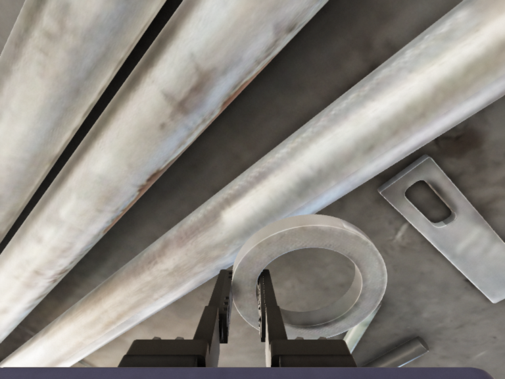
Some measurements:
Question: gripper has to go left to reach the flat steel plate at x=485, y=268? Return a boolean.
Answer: false

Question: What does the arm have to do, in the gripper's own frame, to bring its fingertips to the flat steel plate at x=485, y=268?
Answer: right by 8.1 inches; down by 1.2 inches; forward by 2.6 inches

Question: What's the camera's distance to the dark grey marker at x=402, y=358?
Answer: approx. 10.7 inches

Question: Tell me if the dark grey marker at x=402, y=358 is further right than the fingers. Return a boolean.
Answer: true

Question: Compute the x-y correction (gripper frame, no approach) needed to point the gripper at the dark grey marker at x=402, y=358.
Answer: right by 6.4 inches; down by 5.8 inches

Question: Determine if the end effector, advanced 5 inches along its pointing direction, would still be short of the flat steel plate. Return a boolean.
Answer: false

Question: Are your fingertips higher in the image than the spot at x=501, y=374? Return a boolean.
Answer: true

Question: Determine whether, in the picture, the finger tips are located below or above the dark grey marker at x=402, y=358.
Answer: above

